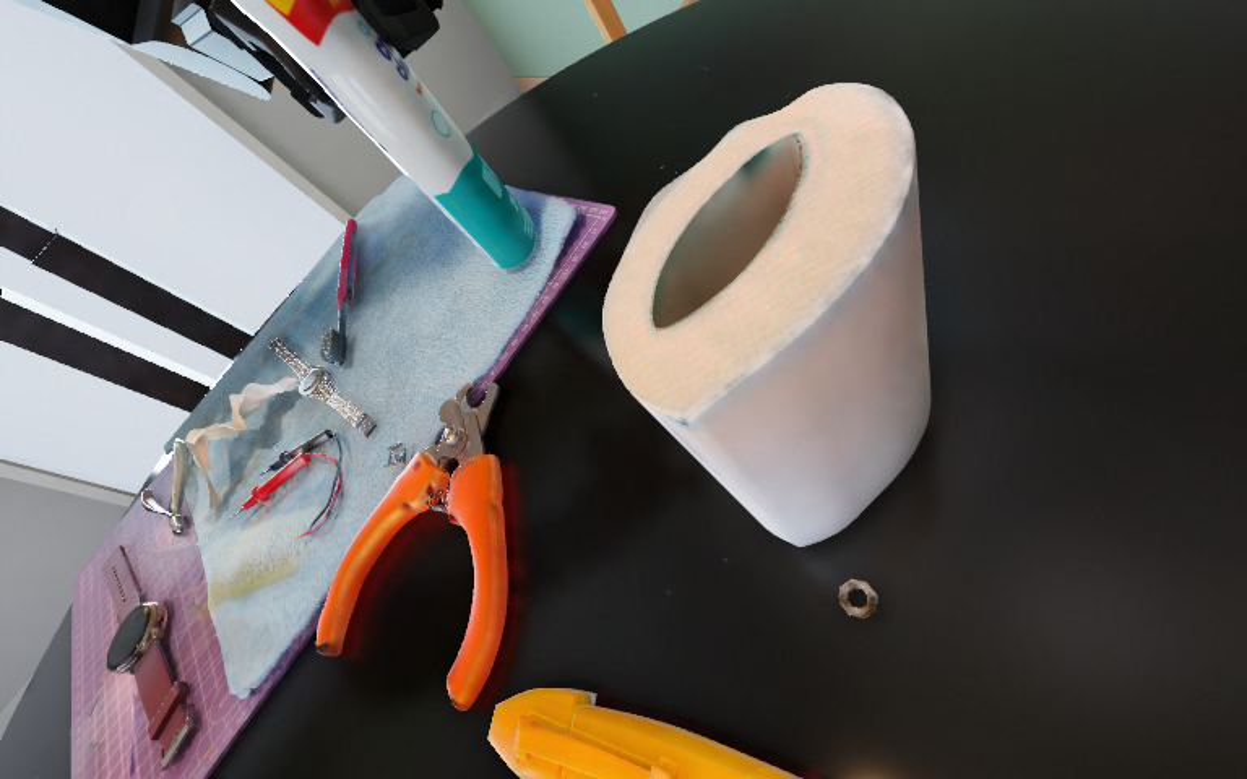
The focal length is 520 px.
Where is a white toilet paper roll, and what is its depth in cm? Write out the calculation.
Position in the image: (798, 351)
Edges: (675, 436), (918, 193)
Size in the image = sqrt((918 - 675)^2 + (436 - 193)^2) = 344 px
Actual size: about 6.4 cm
Depth = focal length * actual size / size in the image = 520 * 6.4 / 344 = 9.7 cm
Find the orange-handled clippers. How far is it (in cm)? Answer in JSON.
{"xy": [409, 490], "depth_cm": 25.3}
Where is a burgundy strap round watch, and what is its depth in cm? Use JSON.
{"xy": [156, 693], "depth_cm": 29.2}
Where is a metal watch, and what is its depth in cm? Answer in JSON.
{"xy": [312, 377], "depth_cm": 36.6}
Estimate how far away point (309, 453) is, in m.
0.32
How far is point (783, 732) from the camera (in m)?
0.15
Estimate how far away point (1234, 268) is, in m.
0.15
